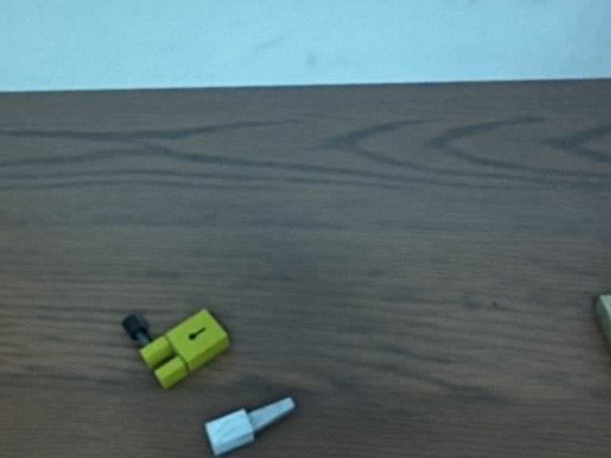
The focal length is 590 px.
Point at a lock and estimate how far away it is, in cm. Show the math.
Position in the image: (196, 341)
Edge pixels: (142, 355), (207, 311)
Apparent size = sqrt((207 - 142)^2 + (355 - 311)^2) = 78 px
Physical size ≈ 5.6 cm
Depth = focal length * physical size / apparent size = 590 * 5.6 / 78 = 42.4 cm
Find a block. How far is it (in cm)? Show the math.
Position in the image: (231, 437)
Edge pixels: (210, 440), (293, 406)
Apparent size = sqrt((293 - 210)^2 + (440 - 406)^2) = 90 px
Physical size ≈ 5.8 cm
Depth = focal length * physical size / apparent size = 590 * 5.8 / 90 = 38.0 cm
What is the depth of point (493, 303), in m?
0.432
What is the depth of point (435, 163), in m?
0.538
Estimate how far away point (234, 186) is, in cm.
54.3
